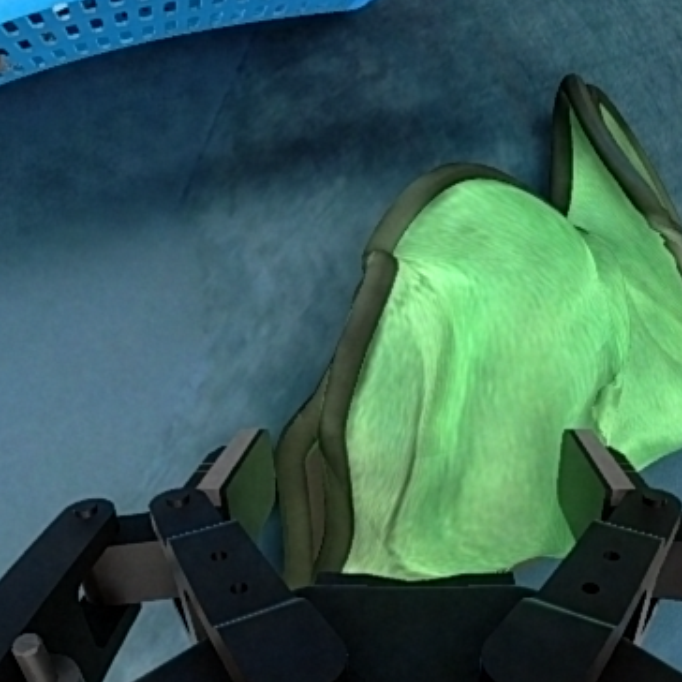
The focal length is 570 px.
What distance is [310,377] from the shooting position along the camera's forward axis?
19.6cm

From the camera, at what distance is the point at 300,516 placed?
171mm

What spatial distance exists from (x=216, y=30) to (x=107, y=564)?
17.9cm

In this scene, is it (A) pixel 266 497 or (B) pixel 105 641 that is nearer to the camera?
(B) pixel 105 641

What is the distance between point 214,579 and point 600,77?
25.4 centimetres

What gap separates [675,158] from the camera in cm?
23.5

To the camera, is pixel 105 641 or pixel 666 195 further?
pixel 666 195

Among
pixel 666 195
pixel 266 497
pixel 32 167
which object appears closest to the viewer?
pixel 266 497

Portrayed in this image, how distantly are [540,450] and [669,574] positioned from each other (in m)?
0.065

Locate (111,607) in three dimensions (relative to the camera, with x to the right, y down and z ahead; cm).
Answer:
(-4.8, 5.2, 10.2)

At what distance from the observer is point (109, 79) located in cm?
18.1

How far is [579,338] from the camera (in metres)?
0.160

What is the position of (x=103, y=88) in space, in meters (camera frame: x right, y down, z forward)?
(-0.086, -0.090, 0.180)

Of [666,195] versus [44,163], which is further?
[666,195]

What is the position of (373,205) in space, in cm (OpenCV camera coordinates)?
(1.1, -4.8, 20.1)

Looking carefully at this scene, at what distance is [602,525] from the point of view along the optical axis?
8.0 centimetres

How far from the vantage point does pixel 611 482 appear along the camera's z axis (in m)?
0.105

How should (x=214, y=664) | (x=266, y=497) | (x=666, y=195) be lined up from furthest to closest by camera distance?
(x=666, y=195) → (x=266, y=497) → (x=214, y=664)

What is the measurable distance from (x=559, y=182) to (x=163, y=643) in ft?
0.734

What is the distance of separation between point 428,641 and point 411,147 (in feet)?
0.583

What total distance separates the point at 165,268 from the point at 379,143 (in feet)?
0.286

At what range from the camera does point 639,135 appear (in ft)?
0.753

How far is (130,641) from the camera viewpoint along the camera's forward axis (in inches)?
7.03
